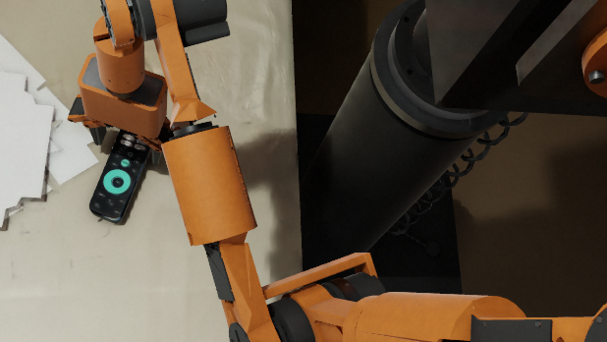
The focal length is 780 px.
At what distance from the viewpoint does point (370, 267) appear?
714 millimetres

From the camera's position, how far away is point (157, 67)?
104.1 centimetres

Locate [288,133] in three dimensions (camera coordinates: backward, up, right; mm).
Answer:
(-1043, 50, -21)

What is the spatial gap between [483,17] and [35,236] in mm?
617

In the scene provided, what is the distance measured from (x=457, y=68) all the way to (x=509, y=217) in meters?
1.423

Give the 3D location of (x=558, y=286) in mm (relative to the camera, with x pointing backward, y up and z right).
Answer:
(-1890, -279, 614)

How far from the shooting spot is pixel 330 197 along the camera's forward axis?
1074mm

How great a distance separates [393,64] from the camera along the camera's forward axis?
31.71 inches

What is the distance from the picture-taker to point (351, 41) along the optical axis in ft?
6.672

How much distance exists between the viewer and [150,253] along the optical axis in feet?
3.105

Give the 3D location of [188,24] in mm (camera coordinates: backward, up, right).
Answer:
(-656, 122, -97)

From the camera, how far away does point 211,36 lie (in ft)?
2.199

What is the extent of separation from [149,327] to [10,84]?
35.6 cm

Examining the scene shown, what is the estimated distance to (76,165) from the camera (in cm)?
96.7

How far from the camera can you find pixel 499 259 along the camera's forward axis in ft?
6.188
